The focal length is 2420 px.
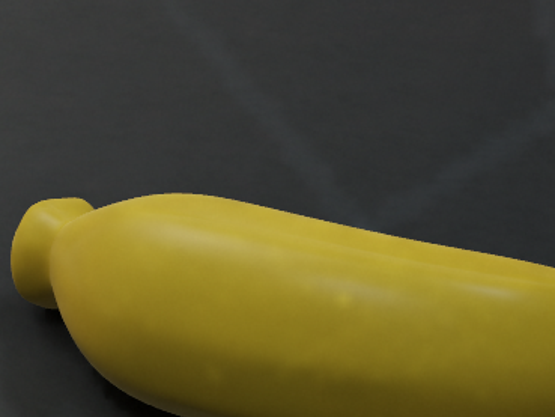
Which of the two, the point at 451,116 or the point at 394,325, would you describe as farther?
the point at 451,116

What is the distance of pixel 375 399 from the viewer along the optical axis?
0.309 meters

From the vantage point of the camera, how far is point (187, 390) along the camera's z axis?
0.319 m

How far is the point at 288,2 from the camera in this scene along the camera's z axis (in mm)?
453

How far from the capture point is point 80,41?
43.8 cm

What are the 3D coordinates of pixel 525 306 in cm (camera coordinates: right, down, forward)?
(3.2, 1.2, 31.0)

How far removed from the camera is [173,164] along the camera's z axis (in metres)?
0.399

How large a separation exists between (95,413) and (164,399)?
0.057ft

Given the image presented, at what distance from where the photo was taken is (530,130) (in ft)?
1.348

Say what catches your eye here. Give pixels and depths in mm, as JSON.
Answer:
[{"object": "yellow banana", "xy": [300, 339], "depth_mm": 310}]

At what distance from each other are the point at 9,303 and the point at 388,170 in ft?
0.235

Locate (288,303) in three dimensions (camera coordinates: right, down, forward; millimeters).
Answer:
(1, 12, 311)

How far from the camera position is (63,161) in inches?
15.73

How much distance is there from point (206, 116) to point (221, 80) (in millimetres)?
14

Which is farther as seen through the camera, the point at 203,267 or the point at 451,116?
the point at 451,116

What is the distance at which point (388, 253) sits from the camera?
0.313 metres
